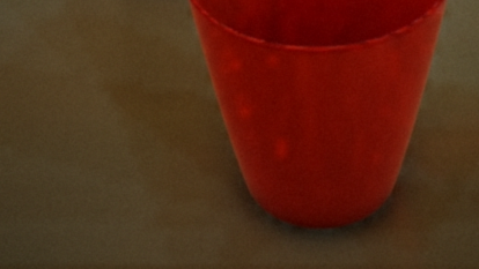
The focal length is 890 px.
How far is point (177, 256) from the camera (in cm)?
28.2
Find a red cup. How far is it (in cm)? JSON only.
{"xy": [314, 89], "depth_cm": 23.5}
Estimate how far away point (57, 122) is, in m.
0.331
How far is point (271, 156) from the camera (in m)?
0.263
